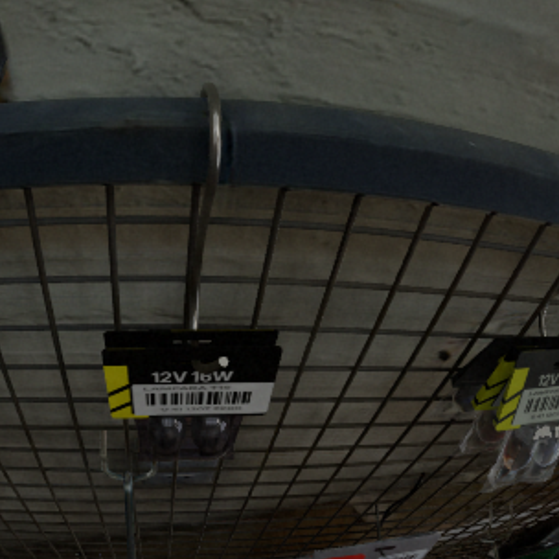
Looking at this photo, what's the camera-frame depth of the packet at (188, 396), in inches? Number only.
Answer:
7.1
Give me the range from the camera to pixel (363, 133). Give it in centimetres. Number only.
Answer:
14.3
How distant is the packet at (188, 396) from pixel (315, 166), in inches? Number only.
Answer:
3.5
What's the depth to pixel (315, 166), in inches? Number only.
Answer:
5.7
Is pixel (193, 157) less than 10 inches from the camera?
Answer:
Yes
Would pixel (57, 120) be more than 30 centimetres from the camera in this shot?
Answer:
No
